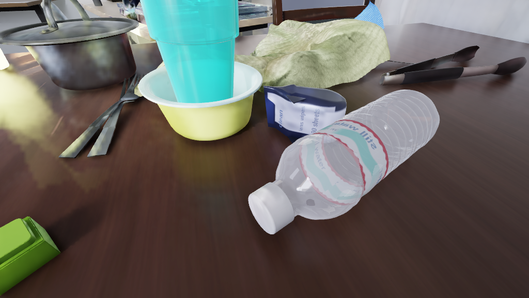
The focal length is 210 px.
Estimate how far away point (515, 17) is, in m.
0.61
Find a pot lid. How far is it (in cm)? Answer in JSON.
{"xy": [29, 34], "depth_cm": 30.6}
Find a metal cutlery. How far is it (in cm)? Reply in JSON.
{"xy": [96, 123], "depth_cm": 26.6}
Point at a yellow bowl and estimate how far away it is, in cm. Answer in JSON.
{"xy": [219, 116], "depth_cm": 22.0}
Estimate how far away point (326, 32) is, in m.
0.37
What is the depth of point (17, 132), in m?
0.27
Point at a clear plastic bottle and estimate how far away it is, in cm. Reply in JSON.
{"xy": [332, 175], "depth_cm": 13.2}
